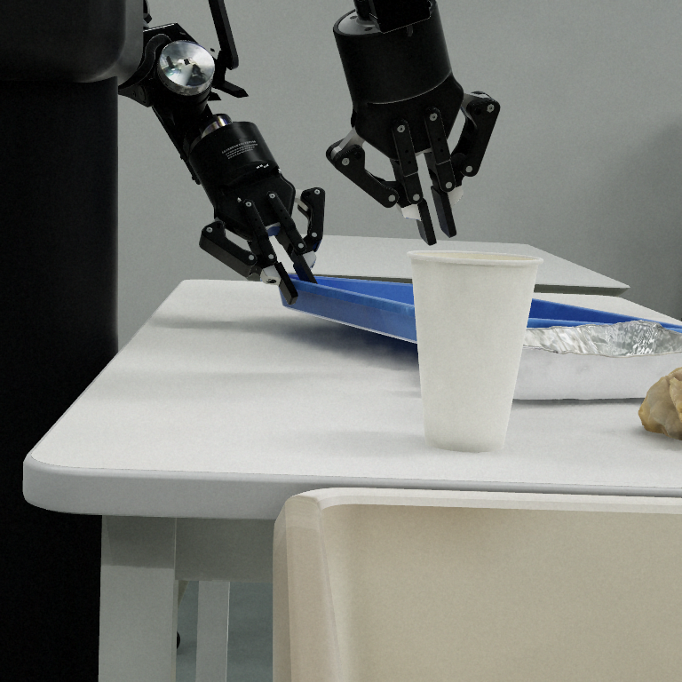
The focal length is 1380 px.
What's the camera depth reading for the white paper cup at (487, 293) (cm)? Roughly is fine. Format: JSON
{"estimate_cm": 76}
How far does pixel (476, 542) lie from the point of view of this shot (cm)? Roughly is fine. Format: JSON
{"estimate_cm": 69}
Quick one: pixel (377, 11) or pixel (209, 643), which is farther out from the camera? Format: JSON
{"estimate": "pixel (209, 643)"}
